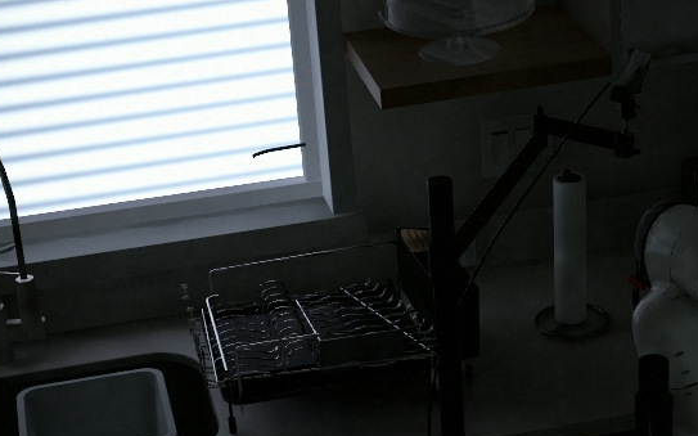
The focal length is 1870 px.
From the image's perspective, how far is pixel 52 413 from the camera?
3.46 metres

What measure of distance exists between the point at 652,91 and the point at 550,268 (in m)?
0.41

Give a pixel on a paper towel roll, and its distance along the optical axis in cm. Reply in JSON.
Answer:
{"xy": [570, 281], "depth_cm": 345.8}

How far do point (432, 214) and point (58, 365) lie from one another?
1.16 metres

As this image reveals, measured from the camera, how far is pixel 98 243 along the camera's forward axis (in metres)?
3.62

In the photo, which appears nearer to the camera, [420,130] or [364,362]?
[364,362]

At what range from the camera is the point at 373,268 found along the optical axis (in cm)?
372.3

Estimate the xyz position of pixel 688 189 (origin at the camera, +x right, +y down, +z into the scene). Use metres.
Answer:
(0.667, -0.056, 3.663)

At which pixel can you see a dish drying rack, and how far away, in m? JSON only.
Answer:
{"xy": [345, 349], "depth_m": 3.219}

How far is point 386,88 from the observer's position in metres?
3.24

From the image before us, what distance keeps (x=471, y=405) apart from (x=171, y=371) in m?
0.62

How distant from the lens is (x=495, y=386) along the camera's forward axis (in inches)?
130.90

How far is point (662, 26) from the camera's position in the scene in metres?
3.29

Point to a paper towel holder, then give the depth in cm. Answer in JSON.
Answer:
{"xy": [563, 326], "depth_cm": 349.7}

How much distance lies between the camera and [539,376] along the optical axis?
3.35 m

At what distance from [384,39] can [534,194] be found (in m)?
0.49

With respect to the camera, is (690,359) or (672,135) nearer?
(690,359)

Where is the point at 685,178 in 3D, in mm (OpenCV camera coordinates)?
(663, -78, 3668)

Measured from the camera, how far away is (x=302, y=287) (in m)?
3.71

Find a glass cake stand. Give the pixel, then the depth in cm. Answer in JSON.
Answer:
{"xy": [463, 43], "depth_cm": 335.3}

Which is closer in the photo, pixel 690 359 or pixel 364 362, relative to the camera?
pixel 690 359
